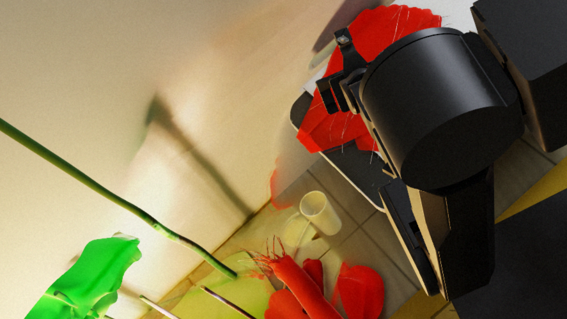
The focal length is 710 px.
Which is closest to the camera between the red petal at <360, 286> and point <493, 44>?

point <493, 44>

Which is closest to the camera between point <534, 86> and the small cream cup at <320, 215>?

point <534, 86>

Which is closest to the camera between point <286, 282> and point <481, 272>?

point <481, 272>

